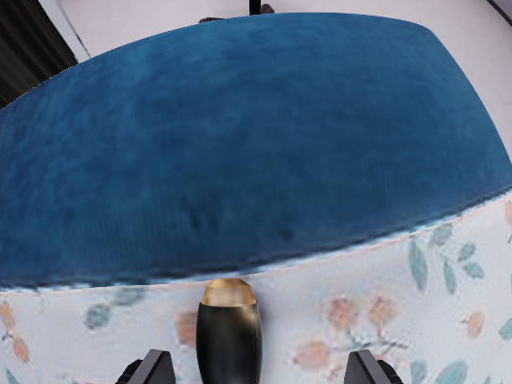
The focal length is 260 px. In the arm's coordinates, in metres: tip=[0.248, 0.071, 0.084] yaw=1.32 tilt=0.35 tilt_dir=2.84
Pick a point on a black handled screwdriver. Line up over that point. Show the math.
Black handled screwdriver: at (235, 304)
Going straight down, the gripper lands at: (259, 360)
Gap right in the image: about -0.010 m
Gap up in the image: about 0.027 m
Image right, in the arm's axes = (cos(yaw), sin(yaw)) = (cos(1.32), sin(1.32)) = (0.248, 0.969)
Image up, in the arm's axes = (-sin(yaw), cos(yaw)) = (-0.969, 0.248)
Move = gap right * image right + gap up * image up = -0.010 * (0.248, 0.969) + 0.027 * (-0.969, 0.248) = (-0.029, -0.003) m
Goal = tip + move = (0.248, 0.071) + (-0.029, -0.003) = (0.219, 0.068) m
Length of the move = sqrt((-0.029)^2 + (-0.003)^2) = 0.029 m
Lined up already (within 0.02 m)? 0.029 >= 0.02, so no
